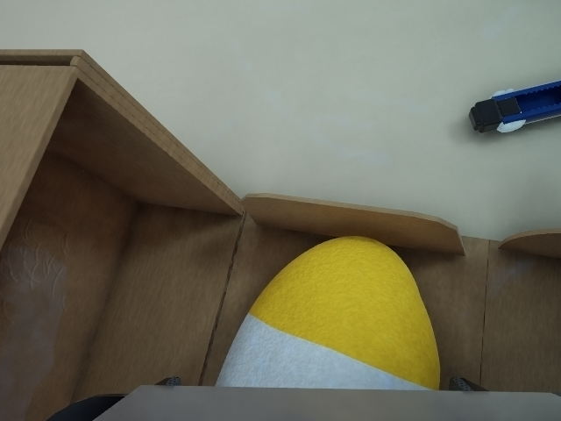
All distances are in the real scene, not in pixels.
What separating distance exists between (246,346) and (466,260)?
0.085 meters

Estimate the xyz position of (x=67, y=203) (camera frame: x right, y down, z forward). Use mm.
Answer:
(-78, -3, 146)

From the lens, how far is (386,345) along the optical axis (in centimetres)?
9.9

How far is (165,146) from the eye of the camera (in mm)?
111

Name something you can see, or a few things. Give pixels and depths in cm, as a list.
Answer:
- blue cutter (531, 103): 14.7 cm

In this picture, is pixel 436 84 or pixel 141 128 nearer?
pixel 141 128

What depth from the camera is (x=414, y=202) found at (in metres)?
0.151

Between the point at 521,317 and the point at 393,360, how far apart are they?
2.34 inches

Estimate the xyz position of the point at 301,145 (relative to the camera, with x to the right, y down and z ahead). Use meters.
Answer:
(0.009, -0.029, 0.172)

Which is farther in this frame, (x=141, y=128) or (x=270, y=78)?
(x=270, y=78)

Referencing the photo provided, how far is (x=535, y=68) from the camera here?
0.512 ft

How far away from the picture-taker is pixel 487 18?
16.9 centimetres

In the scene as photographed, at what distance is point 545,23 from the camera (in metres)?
0.162

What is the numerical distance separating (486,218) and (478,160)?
0.024 meters

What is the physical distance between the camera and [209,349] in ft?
0.491

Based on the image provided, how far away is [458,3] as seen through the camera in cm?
17.6

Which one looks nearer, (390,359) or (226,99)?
(390,359)

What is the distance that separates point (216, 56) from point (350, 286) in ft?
0.491
